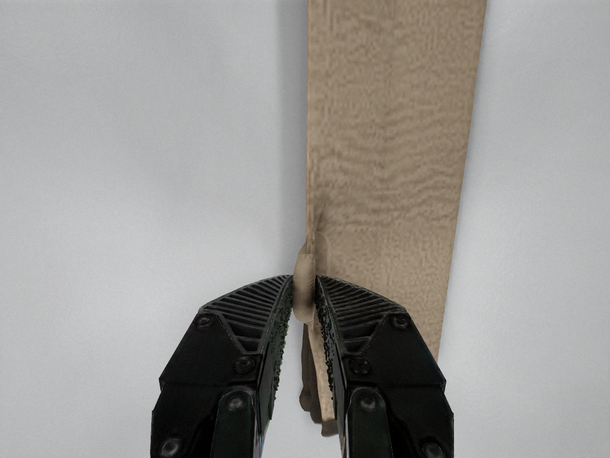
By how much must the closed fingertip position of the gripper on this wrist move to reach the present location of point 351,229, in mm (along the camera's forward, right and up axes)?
(4, 24, 28)

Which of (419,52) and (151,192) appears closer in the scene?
(419,52)

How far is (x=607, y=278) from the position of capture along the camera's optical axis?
185 millimetres

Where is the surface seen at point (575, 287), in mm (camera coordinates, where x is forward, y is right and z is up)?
(187, 161, -35)

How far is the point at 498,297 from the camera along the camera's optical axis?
189mm

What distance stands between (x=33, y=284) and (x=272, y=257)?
146 millimetres

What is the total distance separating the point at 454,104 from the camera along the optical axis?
0.15 m

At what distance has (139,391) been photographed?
21.1 cm

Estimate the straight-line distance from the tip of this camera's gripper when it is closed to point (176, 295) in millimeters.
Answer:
88

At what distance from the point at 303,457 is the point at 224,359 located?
0.640 feet

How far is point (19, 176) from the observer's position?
170mm

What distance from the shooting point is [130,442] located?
225 mm

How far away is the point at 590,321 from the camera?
0.19 meters

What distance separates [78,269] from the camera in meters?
0.19

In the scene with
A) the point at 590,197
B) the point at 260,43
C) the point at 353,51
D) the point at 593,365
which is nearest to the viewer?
the point at 353,51

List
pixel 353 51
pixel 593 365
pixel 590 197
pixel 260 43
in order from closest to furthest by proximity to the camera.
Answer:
1. pixel 353 51
2. pixel 260 43
3. pixel 590 197
4. pixel 593 365

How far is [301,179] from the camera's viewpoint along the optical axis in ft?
0.56

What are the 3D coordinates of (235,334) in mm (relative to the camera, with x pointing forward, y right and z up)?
(101, -22, -34)

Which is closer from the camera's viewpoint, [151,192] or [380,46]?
[380,46]

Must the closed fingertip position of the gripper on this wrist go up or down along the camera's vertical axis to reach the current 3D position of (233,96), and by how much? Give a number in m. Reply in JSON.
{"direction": "up", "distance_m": 0.095}

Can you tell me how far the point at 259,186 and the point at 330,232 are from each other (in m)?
0.05

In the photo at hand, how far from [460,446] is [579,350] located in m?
0.10

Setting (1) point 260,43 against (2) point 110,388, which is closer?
(1) point 260,43

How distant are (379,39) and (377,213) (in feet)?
0.26

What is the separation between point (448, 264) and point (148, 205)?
172 millimetres

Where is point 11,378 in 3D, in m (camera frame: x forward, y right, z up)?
(0.209, -0.196, -0.100)

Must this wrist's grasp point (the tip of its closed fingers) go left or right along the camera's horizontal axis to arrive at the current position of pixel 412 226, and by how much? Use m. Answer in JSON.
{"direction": "right", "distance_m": 0.057}
